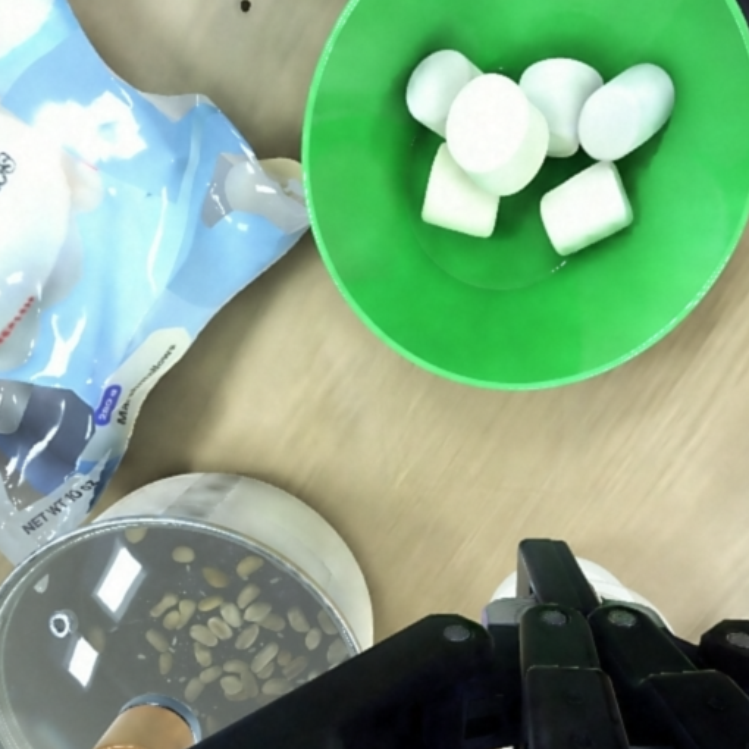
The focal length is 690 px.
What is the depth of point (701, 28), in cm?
23.3
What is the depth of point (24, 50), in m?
0.244
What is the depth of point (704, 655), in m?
0.116
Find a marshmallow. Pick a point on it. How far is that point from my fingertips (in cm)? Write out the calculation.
Where the fingertips would meet: pixel (540, 574), depth: about 16.8 cm
Marshmallow: pixel (624, 109), depth: about 24.7 cm
Ahead = object depth - fingertip depth = 24.7 - 16.8 = 7.9 cm
Right of the fingertips: about 4.9 cm
Down from the fingertips: about -15.5 cm
Total distance = sqrt(ahead^2 + right^2 + down^2) = sqrt(7.9^2 + 4.9^2 + (-15.5)^2) = 18.1 cm
